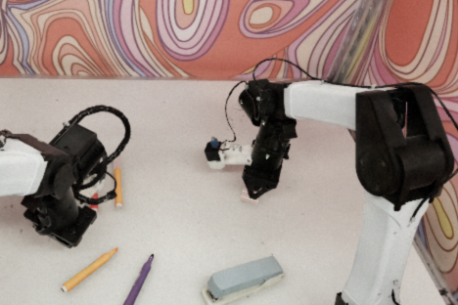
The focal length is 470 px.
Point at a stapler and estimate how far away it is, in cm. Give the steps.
Position in the image: (241, 287)
Edge pixels: (201, 296), (279, 264)
Apparent size = sqrt((279 - 201)^2 + (296 - 264)^2) = 84 px
Actual size ≈ 14.9 cm
Distance from the camera = focal length * actual size / apparent size = 470 * 14.9 / 84 = 83.4 cm
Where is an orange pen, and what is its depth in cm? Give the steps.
Position in the image: (77, 277)
Edge pixels: (62, 290), (118, 249)
Apparent size = sqrt((118 - 62)^2 + (290 - 249)^2) = 69 px
Actual size ≈ 12.3 cm
Distance from the camera = focal length * actual size / apparent size = 470 * 12.3 / 69 = 83.8 cm
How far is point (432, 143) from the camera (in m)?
0.555
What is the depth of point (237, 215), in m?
0.957
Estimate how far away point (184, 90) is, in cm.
122.5
